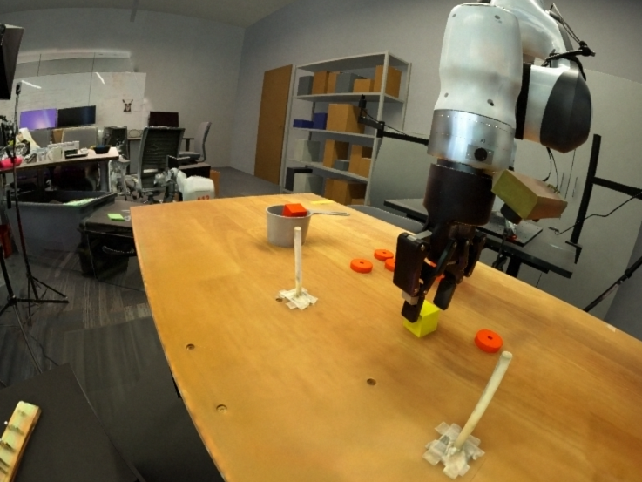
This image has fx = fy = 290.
> hey which is further back, the grey measuring cup near column 284, row 234 or the orange disc near column 489, row 342
Return JSON.
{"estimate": "grey measuring cup"}
> How far does the post near column 297, row 295 lie from the point of view of this shot (cm)? Round it. Return JSON.
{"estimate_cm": 36}
> Along the viewing direction, how far away is the point at column 134, row 217 (cm)? Round it. Return JSON.
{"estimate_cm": 56}
> What distance separates the point at column 510, row 184 from the camera (cm)? Round it. Return JSON.
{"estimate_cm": 17}
> The point at column 496, row 254 vs the point at column 383, row 326, which is nearer the lens? Return JSON.
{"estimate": "point at column 383, row 326"}
